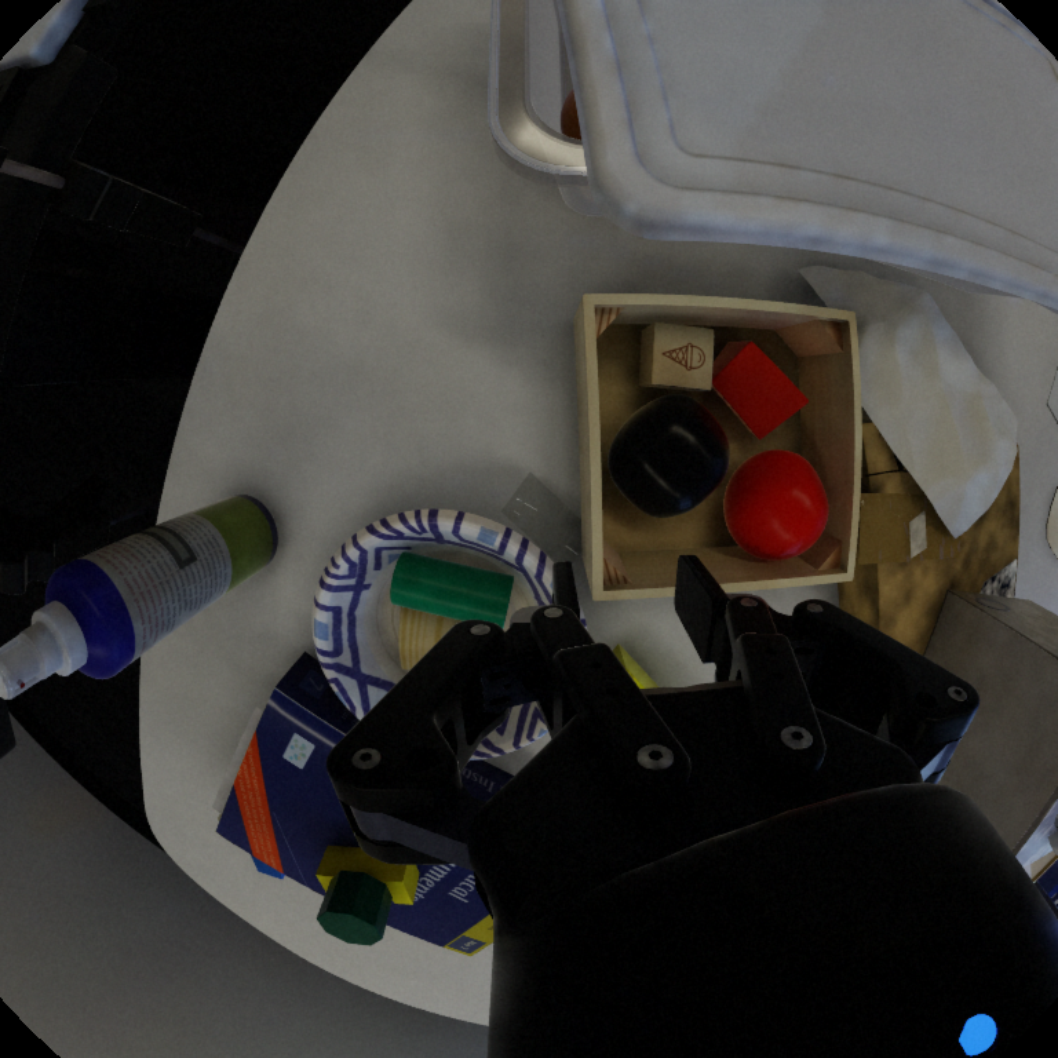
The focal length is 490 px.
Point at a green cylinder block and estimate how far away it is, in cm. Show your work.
Location: (482, 586)
Endpoints: (392, 576), (509, 603)
Apparent span = √((509 - 392)² + (603 - 576)²) = 120 px
Actual span ≈ 5.9 cm
Depth = focal length × actual span / apparent span = 490 × 5.9 / 120 = 24.1 cm
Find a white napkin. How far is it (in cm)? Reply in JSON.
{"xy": [976, 434], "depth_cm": 17.6}
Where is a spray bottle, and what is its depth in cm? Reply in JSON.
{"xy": [106, 587], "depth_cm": 13.4}
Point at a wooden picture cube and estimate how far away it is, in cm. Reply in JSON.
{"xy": [686, 354], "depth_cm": 20.3}
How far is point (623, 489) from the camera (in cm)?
22.0
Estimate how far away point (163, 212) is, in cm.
16.5
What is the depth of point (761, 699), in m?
0.079
